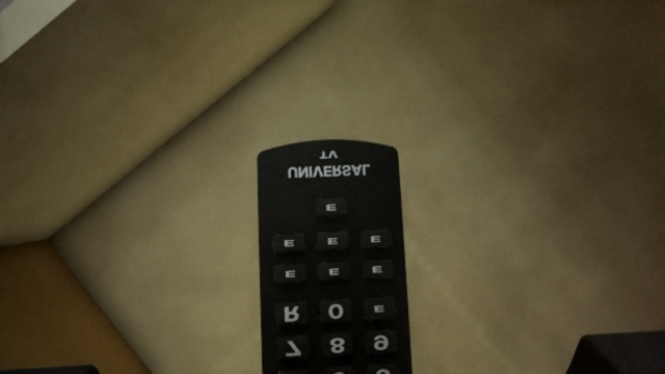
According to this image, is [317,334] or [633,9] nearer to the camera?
[317,334]

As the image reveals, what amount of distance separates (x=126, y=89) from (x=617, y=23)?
276 millimetres

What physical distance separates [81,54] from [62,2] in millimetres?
24

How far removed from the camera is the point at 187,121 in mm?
258

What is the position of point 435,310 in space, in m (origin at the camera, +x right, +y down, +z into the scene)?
(0.063, 0.075, 0.257)

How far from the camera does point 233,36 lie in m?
0.21

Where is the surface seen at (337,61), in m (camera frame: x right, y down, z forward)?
(0.003, -0.077, 0.259)

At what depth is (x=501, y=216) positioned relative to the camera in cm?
25.6

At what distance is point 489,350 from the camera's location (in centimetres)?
25.6

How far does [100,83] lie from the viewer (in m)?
0.17

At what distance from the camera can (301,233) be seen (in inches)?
5.42

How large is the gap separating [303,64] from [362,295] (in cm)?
16.7

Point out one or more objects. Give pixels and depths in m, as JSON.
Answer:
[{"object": "black remote control", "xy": [342, 328], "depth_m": 0.136}]

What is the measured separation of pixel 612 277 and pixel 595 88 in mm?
114

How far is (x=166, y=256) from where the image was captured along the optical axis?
0.862ft

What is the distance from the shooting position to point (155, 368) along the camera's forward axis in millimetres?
263

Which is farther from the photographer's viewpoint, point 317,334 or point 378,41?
point 378,41
